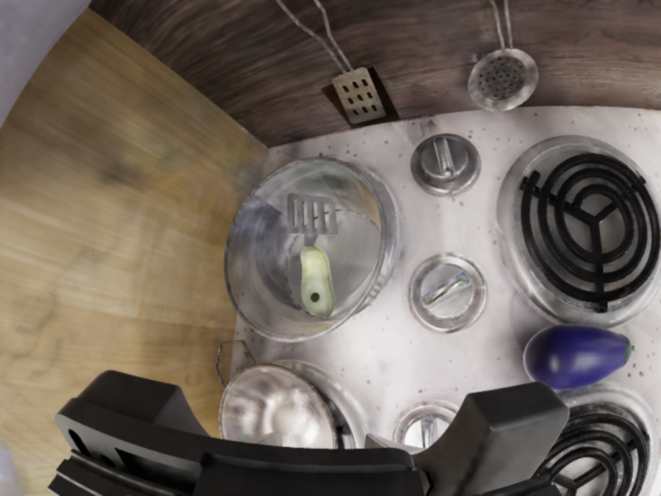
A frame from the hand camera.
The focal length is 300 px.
Relative to the camera, the purple eggplant at x=554, y=351 sits at a depth of four inches.
Relative to the camera, the silver round skimmer at x=516, y=99 sits at a depth of six inches.
Relative to the camera, the metal slotted spatula at x=349, y=108 sits at a depth of eight inches.
Relative to the camera, the spot at x=71, y=102 sits at a depth of five inches.
Relative to the camera, the spot at x=347, y=46 sits at a depth of seven inches.
Relative to the camera, the spot at x=465, y=272 sits at a depth of six inches.
